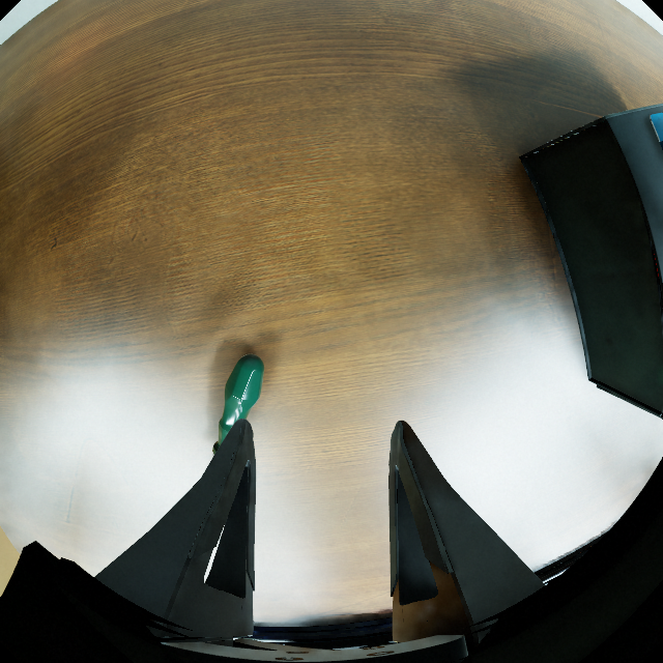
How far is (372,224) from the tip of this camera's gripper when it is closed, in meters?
0.117

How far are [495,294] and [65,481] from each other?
38.9 cm

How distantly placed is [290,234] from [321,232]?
1.7cm

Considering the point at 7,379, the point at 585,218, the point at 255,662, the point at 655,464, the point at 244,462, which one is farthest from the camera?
the point at 655,464

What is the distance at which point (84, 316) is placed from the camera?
0.169 metres

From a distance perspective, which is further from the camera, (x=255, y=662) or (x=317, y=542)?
(x=317, y=542)

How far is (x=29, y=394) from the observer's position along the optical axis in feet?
0.581

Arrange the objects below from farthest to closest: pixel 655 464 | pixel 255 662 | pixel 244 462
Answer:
pixel 655 464
pixel 244 462
pixel 255 662

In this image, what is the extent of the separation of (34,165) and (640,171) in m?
0.396

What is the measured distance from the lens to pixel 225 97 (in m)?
0.147

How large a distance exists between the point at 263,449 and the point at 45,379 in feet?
0.627

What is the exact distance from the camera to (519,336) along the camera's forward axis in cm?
18.4

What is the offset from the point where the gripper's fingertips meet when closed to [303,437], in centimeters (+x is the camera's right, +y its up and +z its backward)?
(-1.5, -3.1, -8.4)

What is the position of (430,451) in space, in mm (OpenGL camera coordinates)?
(68, -82, -197)

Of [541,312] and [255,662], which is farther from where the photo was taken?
[541,312]

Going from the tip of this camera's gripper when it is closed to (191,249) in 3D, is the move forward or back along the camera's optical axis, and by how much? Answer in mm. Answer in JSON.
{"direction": "forward", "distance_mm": 59}

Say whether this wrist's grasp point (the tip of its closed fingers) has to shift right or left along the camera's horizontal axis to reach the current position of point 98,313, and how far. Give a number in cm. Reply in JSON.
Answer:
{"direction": "left", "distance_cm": 15.2}

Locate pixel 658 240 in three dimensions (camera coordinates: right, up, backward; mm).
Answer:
(164, 46, -90)

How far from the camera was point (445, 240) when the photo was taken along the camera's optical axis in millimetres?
171

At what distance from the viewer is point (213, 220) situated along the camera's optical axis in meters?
0.163

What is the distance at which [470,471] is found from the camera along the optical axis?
0.203 metres

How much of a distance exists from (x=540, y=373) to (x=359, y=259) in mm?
154

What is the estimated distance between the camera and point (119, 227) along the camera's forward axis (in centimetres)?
15.9

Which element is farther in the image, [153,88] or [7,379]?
[7,379]

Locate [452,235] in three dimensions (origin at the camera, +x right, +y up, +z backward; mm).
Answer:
(71, 57, -170)

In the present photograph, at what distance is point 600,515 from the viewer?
0.236 metres

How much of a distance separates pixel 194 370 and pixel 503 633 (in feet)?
0.636
